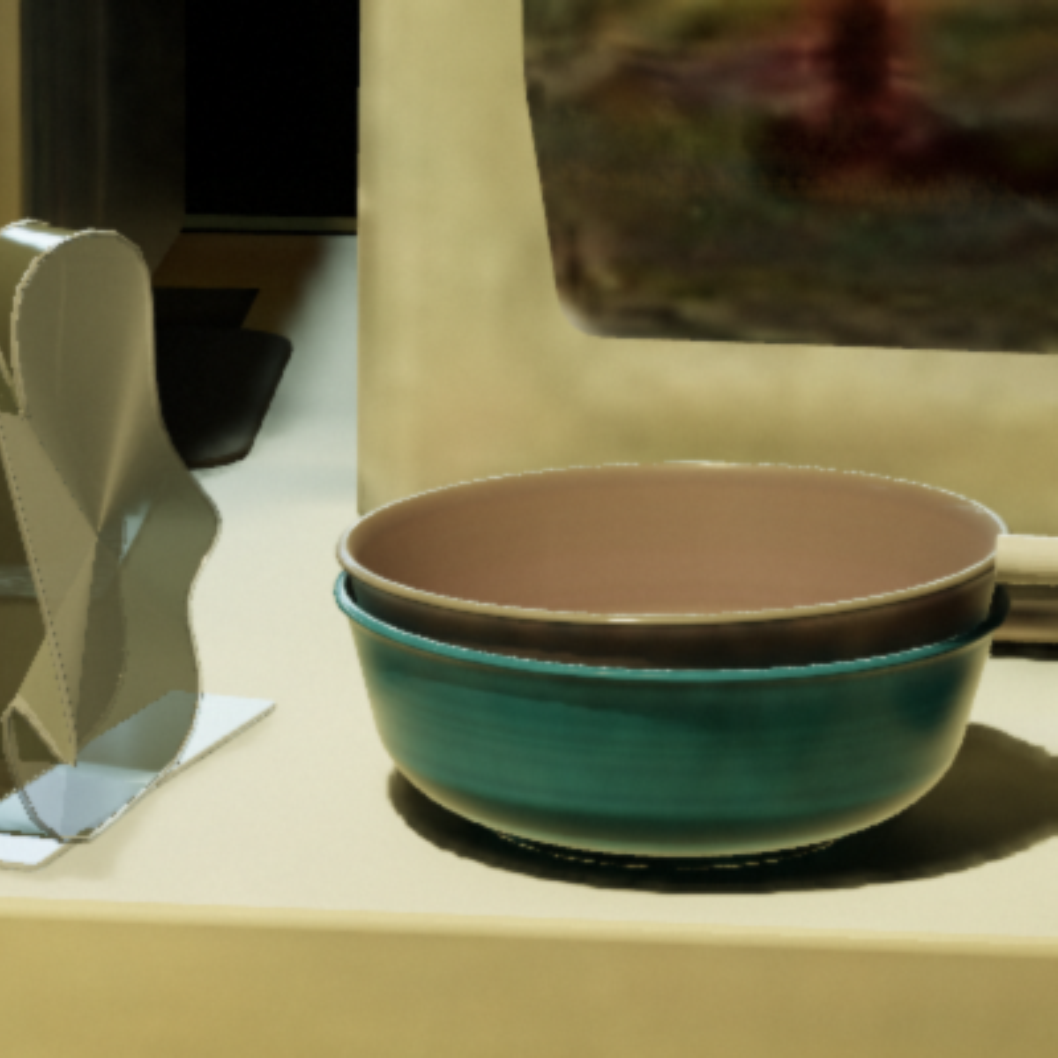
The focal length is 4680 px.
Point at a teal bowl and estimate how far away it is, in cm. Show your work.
Pixel: (591, 752)
Opposite edges: (373, 717), (965, 727)
Apparent size = √((965 − 373)² + (727 − 717)²) = 592 px
Physical size ≈ 10.0 cm
Depth = focal length × physical size / apparent size = 4680 × 10.0 / 592 = 79.1 cm
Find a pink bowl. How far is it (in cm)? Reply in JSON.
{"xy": [654, 562], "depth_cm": 86.8}
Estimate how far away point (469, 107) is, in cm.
90.7
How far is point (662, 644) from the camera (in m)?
0.761
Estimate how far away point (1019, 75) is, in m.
0.884
